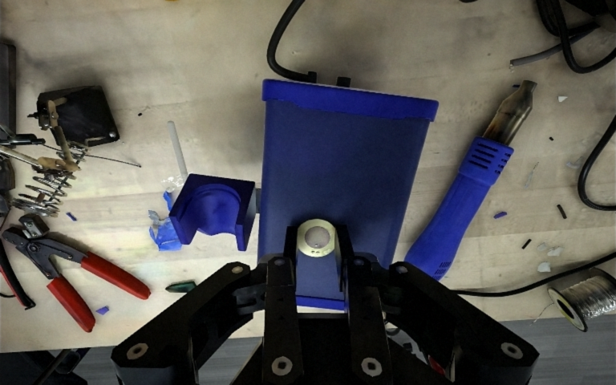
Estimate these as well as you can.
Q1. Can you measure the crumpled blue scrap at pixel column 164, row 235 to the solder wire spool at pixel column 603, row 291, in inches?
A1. 19.9

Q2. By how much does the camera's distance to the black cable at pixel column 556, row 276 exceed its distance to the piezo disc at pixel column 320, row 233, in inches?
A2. 6.6

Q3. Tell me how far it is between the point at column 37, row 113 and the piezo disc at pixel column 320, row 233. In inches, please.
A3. 9.6

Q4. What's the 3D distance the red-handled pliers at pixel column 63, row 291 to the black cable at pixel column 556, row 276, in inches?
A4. 24.1

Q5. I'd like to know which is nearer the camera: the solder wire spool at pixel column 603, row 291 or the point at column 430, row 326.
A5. point at column 430, row 326

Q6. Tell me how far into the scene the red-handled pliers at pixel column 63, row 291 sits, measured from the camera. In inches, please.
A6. 14.3

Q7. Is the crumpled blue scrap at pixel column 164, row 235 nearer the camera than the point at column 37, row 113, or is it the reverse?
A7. point at column 37, row 113

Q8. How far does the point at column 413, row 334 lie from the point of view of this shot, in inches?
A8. 4.9

